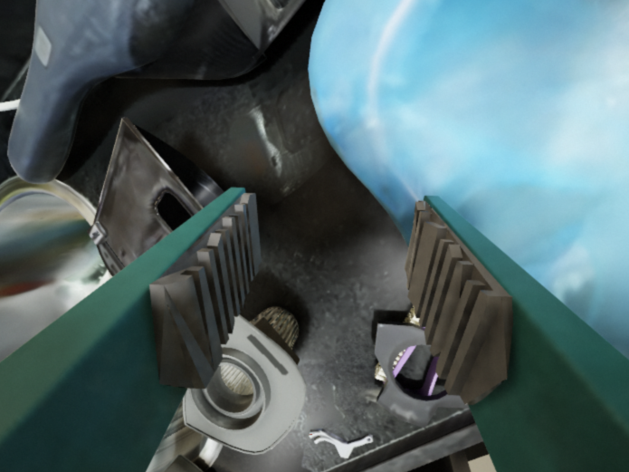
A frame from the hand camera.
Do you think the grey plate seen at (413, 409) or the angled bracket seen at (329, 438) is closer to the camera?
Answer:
grey plate
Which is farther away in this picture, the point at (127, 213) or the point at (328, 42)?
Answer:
point at (127, 213)
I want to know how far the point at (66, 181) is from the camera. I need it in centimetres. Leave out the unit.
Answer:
33.2
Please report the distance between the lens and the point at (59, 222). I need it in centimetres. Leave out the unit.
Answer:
46.1
